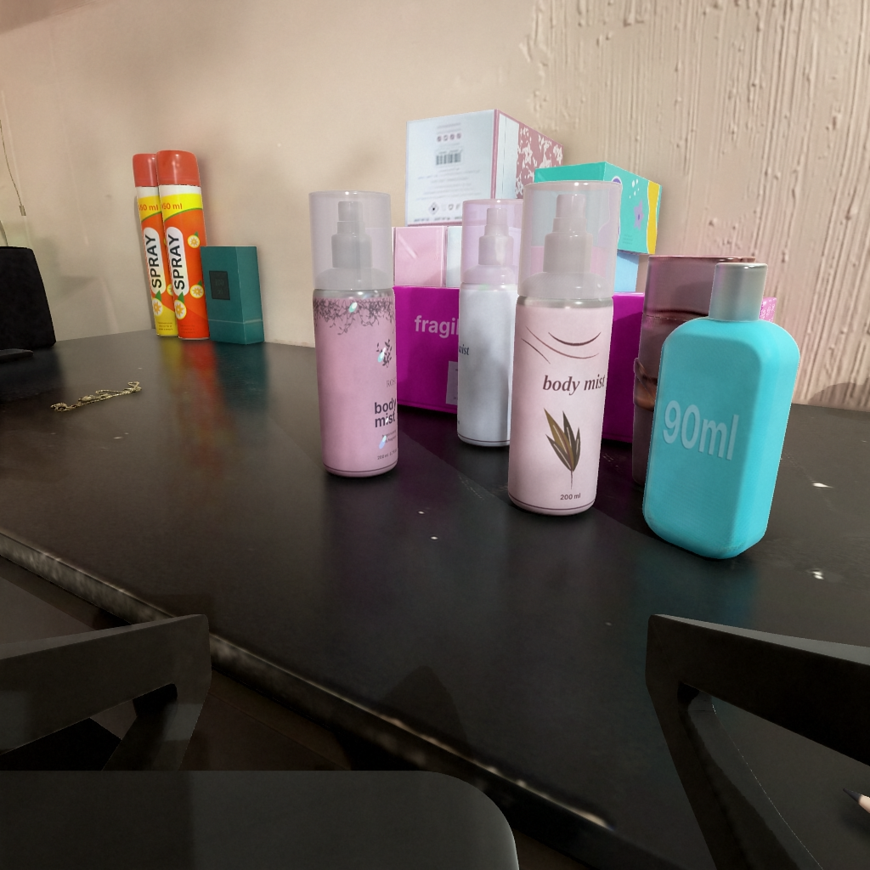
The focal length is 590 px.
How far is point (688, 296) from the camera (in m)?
0.319
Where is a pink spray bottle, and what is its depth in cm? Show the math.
Location: (352, 421)
Endpoints: (353, 289), (357, 477)
Size in the image = sqrt((357 - 353)**2 + (477 - 289)**2) = 188 px
True size ~ 11.9 cm
Distance from the camera = focal length * true size / size in the image = 590 * 11.9 / 188 = 37.3 cm
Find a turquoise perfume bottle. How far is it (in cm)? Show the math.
Location: (725, 491)
Endpoints: (692, 551), (737, 321)
Size in the image = sqrt((737 - 692)**2 + (551 - 321)**2) = 234 px
True size ~ 11.2 cm
Distance from the camera = focal length * true size / size in the image = 590 * 11.2 / 234 = 28.2 cm
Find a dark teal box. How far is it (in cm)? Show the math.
Location: (229, 302)
Endpoints: (228, 246), (236, 343)
Size in the image = sqrt((236 - 228)**2 + (343 - 246)**2) = 97 px
True size ~ 14.2 cm
Distance from the camera = focal length * true size / size in the image = 590 * 14.2 / 97 = 86.4 cm
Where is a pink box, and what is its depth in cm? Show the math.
Location: (426, 260)
Endpoints: (420, 286), (421, 227)
Size in the image = sqrt((421 - 420)**2 + (286 - 227)**2) = 59 px
True size ~ 5.0 cm
Distance from the camera = focal length * true size / size in the image = 590 * 5.0 / 59 = 50.0 cm
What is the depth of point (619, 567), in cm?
28.1
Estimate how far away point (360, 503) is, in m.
0.350
